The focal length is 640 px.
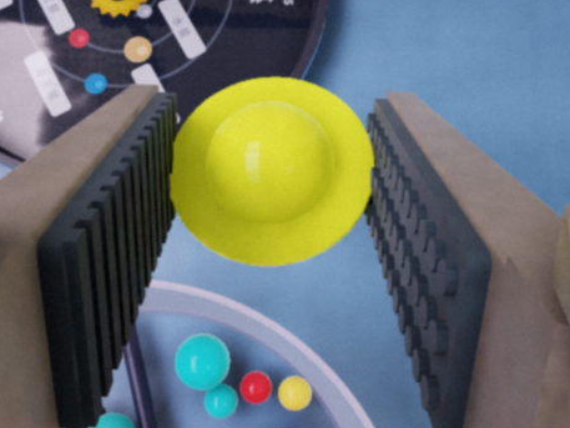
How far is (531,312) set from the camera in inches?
1.68

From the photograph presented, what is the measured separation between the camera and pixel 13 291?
4.5cm

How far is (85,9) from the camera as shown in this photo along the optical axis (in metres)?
0.190

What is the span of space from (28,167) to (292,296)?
124 mm

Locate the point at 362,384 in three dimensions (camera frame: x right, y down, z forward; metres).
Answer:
(0.021, 0.047, 0.176)

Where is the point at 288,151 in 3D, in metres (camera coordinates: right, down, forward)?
(0.001, -0.009, 0.088)

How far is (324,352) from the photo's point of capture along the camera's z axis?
177 millimetres

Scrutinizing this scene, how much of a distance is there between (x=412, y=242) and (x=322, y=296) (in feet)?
0.367

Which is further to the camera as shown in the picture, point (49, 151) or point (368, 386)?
point (368, 386)

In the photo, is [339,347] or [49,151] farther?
[339,347]

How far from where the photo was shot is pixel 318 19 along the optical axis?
18.3cm

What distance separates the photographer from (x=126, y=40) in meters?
0.189

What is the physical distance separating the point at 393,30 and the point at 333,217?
122 millimetres

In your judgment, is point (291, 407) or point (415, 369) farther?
point (291, 407)

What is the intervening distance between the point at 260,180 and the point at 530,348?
0.051 metres

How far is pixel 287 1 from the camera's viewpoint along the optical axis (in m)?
0.193

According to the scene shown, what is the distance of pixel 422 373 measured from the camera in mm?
61
